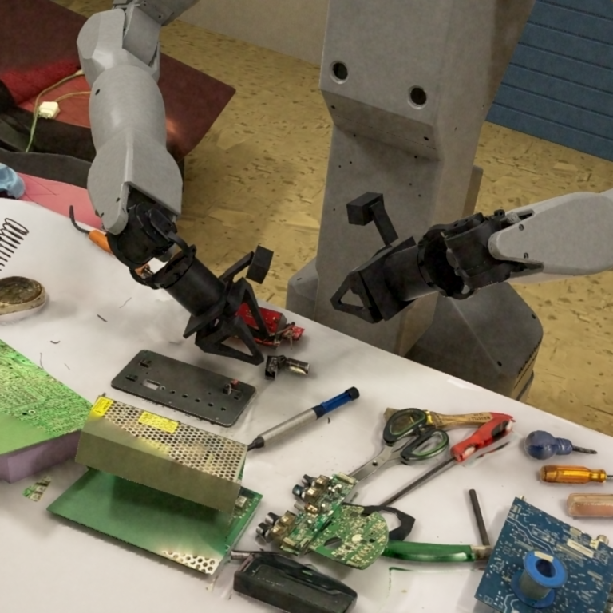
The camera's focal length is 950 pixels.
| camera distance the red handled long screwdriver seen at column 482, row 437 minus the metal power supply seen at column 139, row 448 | 183 millimetres |
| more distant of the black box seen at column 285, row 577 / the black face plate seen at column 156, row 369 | the black face plate |
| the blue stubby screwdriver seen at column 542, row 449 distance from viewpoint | 1174 millimetres |
